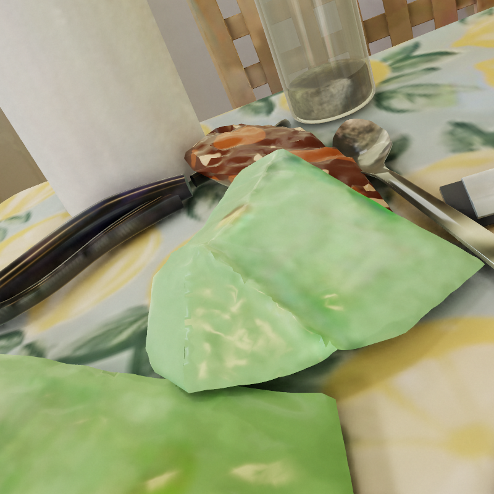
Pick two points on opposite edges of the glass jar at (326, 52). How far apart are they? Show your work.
True size ≈ 5.2 cm
Endpoints: (274, 64), (366, 44)
Size in the image = √((366 − 274)² + (64 − 44)²) = 94 px
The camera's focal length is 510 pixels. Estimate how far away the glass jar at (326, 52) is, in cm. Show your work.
Depth = focal length × true size ÷ size in the image = 510 × 5.2 ÷ 94 = 28.2 cm
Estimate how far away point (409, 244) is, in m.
0.16
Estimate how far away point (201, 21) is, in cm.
63.2
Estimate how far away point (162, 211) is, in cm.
26.5
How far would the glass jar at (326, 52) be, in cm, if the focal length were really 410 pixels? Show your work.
Depth = focal length × true size ÷ size in the image = 410 × 5.2 ÷ 94 = 22.7 cm
